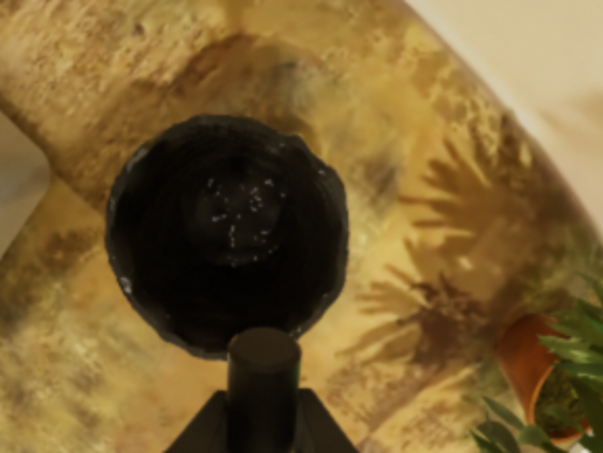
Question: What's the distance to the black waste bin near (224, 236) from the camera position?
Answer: 72.4 cm

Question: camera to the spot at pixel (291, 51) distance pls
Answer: 69.8 cm

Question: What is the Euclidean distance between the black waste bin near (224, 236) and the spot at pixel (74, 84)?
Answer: 35.3 cm

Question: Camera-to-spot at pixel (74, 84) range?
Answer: 67.6 cm

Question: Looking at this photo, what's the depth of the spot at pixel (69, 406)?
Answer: 79.1 cm

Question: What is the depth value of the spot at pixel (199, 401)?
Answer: 80.8 cm

